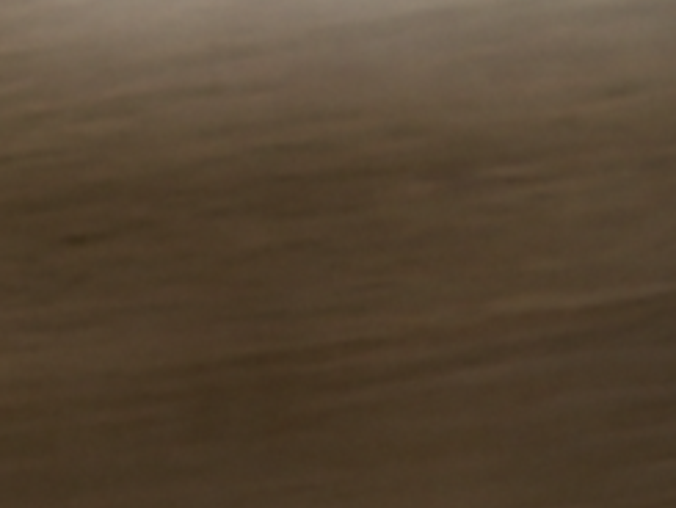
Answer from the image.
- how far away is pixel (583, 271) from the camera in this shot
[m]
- Around 0.139 m.
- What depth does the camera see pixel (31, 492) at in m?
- Around 0.130 m.
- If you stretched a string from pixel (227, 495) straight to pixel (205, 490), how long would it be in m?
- Around 0.003 m.
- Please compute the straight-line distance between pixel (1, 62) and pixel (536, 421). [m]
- Around 0.087 m.
